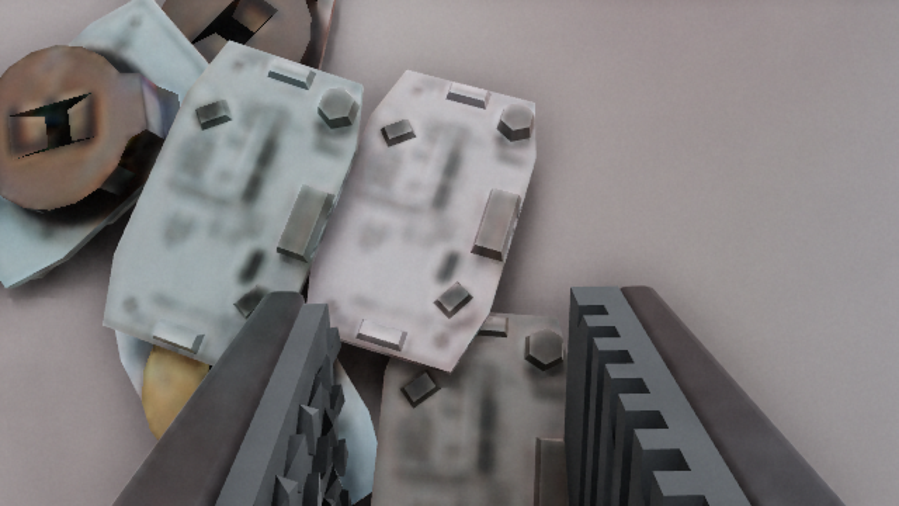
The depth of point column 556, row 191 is 8 centimetres.
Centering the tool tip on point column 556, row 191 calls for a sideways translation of 1 centimetre to the right.
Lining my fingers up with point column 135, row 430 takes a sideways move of 3 centimetres to the left.
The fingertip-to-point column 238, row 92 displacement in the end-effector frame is 2 centimetres to the left, 3 centimetres up and 2 centimetres forward.
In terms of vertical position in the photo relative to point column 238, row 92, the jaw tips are further down.
